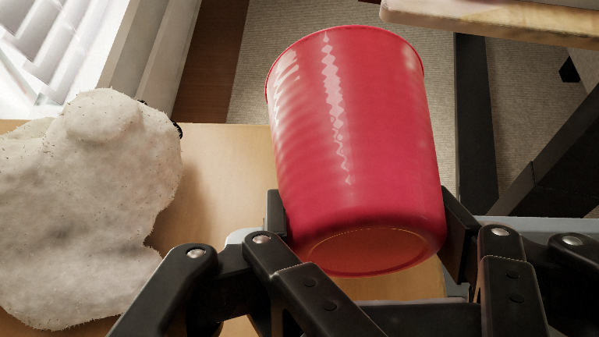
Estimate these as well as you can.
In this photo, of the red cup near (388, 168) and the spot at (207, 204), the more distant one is the spot at (207, 204).
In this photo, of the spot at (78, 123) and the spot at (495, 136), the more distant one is the spot at (495, 136).
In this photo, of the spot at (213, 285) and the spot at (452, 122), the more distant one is the spot at (452, 122).
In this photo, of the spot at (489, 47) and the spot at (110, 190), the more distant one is the spot at (489, 47).
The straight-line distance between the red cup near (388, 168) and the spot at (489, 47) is one hundred fifty-one centimetres.
